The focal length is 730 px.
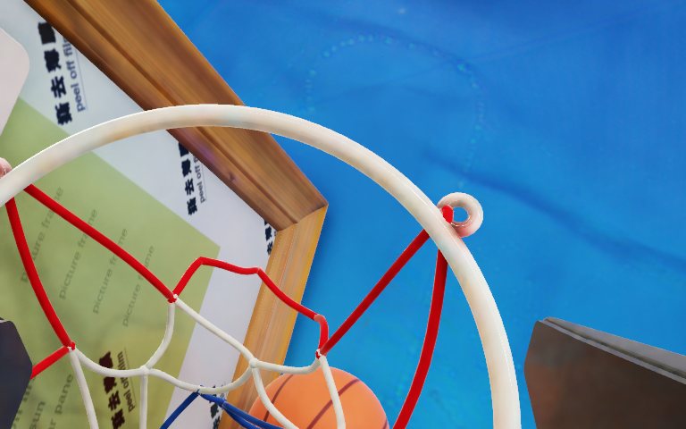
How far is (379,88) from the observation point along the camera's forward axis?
0.419 metres

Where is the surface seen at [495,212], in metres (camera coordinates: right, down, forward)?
(0.082, -0.001, 0.394)

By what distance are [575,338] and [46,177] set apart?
178 millimetres

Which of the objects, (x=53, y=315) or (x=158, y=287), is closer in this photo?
(x=53, y=315)

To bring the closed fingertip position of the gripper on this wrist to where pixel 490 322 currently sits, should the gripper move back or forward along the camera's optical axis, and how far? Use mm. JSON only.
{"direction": "forward", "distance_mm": 43}

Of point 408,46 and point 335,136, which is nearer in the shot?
point 335,136

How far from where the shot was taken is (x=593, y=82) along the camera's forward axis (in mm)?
420

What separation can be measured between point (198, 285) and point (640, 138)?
26.1 cm

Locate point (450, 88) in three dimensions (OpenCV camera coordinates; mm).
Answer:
(62, -72, 418)

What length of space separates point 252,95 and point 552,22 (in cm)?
18.3

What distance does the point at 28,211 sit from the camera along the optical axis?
0.700ft

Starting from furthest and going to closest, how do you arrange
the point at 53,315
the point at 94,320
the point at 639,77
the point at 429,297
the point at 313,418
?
1. the point at 639,77
2. the point at 429,297
3. the point at 313,418
4. the point at 94,320
5. the point at 53,315

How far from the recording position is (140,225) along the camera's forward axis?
0.261 meters

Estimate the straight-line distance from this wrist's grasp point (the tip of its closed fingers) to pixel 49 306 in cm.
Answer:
11.4

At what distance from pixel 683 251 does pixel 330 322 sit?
191 millimetres

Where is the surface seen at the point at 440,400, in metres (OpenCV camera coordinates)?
(0.049, 0.092, 0.361)

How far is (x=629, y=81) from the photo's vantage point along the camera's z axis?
42.0cm

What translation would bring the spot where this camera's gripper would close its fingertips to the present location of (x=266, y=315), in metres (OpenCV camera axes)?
(-0.027, 0.030, 0.240)

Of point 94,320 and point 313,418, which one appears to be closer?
point 94,320

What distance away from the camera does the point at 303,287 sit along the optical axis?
368mm

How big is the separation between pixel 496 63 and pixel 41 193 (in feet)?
0.985

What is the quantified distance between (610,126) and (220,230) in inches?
9.21

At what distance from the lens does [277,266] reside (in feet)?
1.157

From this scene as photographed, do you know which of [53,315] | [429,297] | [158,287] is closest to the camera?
[53,315]

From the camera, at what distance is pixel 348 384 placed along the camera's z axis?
301 mm

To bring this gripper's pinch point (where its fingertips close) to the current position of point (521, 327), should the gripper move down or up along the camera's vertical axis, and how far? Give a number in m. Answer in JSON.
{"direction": "down", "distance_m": 0.039}

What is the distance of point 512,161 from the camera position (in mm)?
403
